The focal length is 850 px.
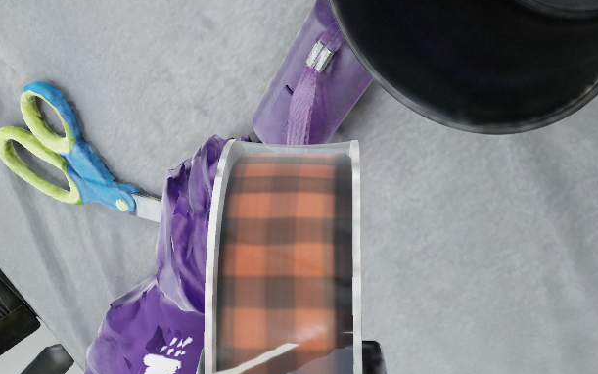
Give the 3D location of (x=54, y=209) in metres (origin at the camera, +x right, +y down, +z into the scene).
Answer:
(-0.175, 0.016, 0.606)

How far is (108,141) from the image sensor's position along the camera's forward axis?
0.528 meters

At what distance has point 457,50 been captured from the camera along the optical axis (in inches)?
9.65

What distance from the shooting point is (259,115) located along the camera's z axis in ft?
1.284

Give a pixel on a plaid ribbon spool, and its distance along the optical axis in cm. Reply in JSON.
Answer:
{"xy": [306, 198], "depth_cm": 16.1}

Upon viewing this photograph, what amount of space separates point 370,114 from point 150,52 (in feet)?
0.459

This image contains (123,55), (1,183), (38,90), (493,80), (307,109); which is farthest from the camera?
(1,183)

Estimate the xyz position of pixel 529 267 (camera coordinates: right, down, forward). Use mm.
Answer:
(106, 37, 385)

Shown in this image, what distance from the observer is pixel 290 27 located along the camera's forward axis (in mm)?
402

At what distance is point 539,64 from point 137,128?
31.1cm

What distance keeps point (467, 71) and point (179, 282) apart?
246mm

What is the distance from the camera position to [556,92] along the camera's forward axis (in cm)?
21.7

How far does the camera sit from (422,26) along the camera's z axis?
24.5 cm

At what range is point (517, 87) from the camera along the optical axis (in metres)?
0.230

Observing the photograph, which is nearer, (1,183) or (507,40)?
(507,40)

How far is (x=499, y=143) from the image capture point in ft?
1.185

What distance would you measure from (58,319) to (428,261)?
1.235 ft

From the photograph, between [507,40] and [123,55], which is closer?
[507,40]
